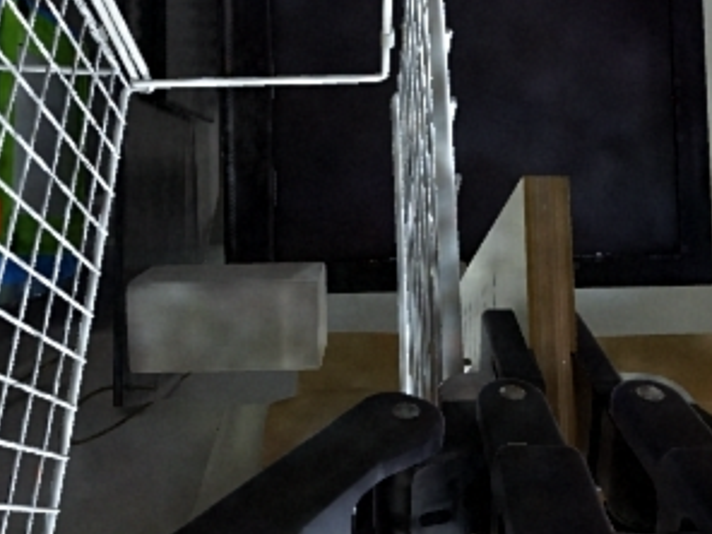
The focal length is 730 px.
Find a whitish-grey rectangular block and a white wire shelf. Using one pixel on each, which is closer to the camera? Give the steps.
Whitish-grey rectangular block: at (285, 297), depth ≈ 76.2 cm
White wire shelf: at (424, 20), depth ≈ 30.8 cm
Comparison: 30.8 < 76.2
Closer: white wire shelf
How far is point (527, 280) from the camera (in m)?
0.146
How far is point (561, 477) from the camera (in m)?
0.091
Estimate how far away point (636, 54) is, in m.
0.930
